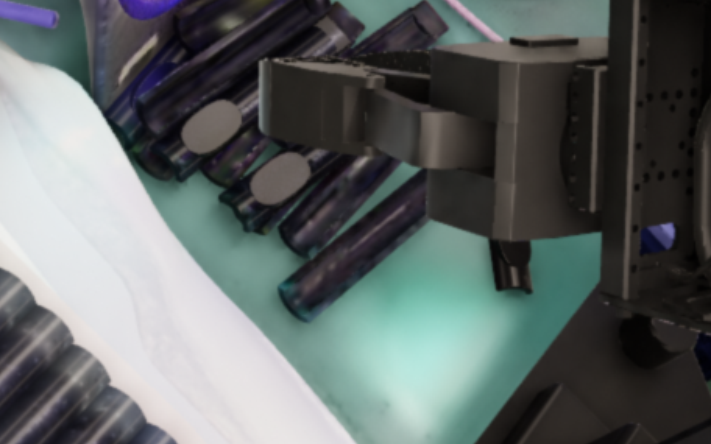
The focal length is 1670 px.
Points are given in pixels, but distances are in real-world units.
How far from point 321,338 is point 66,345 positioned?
0.416ft

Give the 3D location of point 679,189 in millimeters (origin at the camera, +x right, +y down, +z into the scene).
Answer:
(97, -10, 500)

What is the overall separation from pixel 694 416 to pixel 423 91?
3.232 ft

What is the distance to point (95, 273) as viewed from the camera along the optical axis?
0.730 m

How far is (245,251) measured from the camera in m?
0.774

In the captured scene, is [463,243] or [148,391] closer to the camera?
[148,391]

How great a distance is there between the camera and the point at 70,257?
728 millimetres

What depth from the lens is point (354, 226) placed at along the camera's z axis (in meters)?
0.799

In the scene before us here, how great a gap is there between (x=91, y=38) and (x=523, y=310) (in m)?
0.259

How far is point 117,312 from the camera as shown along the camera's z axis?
2.391ft

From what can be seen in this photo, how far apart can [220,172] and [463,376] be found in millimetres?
153

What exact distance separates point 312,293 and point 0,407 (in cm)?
16.2

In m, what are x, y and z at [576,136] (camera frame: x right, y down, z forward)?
(0.065, -0.025, 0.491)

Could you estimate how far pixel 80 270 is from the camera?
728 mm

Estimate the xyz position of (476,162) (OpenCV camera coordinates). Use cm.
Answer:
(3.7, -1.8, 51.1)

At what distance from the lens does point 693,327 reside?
0.463 m

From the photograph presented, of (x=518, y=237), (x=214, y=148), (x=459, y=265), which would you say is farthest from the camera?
(x=459, y=265)

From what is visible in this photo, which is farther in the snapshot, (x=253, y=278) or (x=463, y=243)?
(x=463, y=243)

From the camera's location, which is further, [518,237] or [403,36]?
[403,36]

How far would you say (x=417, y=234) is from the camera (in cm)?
82.5

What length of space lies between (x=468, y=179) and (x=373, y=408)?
11.30 inches

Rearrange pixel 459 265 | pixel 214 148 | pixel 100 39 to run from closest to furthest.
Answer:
pixel 100 39 → pixel 214 148 → pixel 459 265

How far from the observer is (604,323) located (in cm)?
146.5
